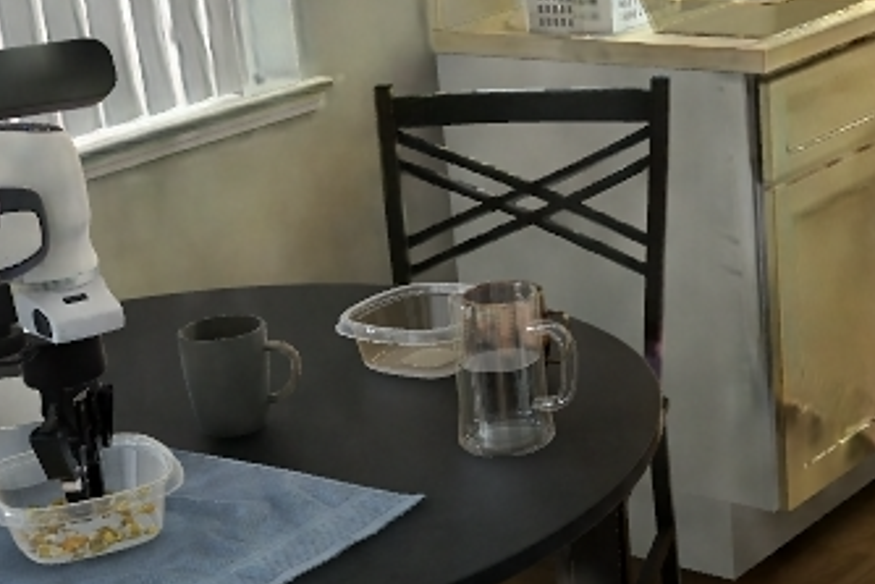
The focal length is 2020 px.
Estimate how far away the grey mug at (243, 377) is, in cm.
217.3
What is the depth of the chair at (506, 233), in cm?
309.1
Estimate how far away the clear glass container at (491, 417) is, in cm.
198.5
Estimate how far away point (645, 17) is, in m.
3.276
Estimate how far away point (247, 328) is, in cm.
208.4
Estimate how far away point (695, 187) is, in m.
3.152
